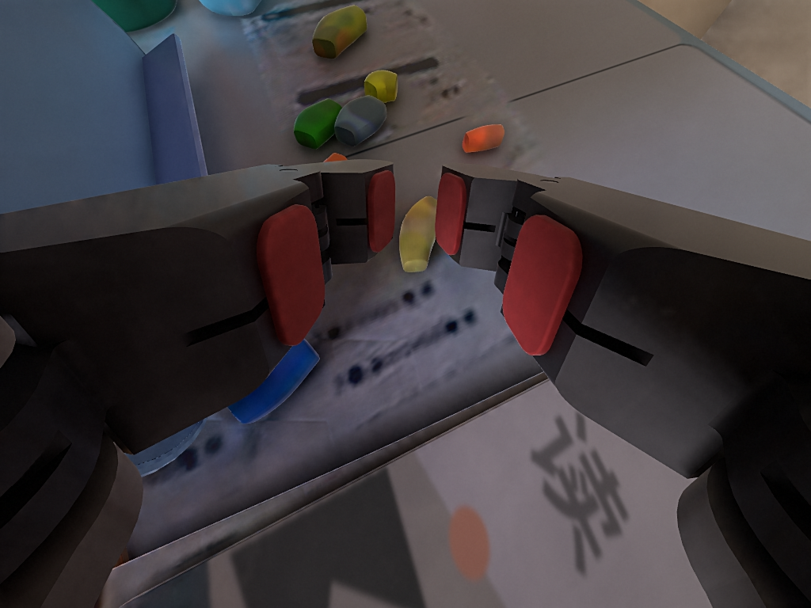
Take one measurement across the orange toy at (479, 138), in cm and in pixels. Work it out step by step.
True size ~ 3.1 cm
Endpoints: (462, 142), (504, 134)
Size in the image = sqrt((504 - 462)**2 + (142 - 134)**2) = 43 px
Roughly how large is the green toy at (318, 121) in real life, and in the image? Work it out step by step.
True size ~ 4.3 cm
Endpoints: (298, 142), (337, 102)
Size in the image = sqrt((337 - 298)**2 + (142 - 102)**2) = 56 px
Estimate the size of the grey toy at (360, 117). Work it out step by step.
True size ~ 4.5 cm
Endpoints: (335, 135), (383, 102)
Size in the image = sqrt((383 - 335)**2 + (135 - 102)**2) = 58 px
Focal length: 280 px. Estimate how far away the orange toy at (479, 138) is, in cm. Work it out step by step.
Distance from the camera = focal length * true size / size in the image = 280 * 3.1 / 43 = 20.2 cm
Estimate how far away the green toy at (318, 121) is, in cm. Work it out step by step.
Distance from the camera = focal length * true size / size in the image = 280 * 4.3 / 56 = 21.5 cm
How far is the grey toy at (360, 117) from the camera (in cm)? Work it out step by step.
Distance from the camera = focal length * true size / size in the image = 280 * 4.5 / 58 = 21.7 cm
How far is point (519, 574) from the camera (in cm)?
10.4
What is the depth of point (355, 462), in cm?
12.3
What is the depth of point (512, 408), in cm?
12.7
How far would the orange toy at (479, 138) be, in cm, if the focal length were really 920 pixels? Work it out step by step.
Distance from the camera = focal length * true size / size in the image = 920 * 3.1 / 43 = 66.3 cm
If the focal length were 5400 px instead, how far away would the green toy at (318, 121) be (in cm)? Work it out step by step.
Distance from the camera = focal length * true size / size in the image = 5400 * 4.3 / 56 = 414.6 cm
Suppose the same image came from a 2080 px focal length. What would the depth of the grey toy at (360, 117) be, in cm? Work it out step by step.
Distance from the camera = focal length * true size / size in the image = 2080 * 4.5 / 58 = 161.4 cm
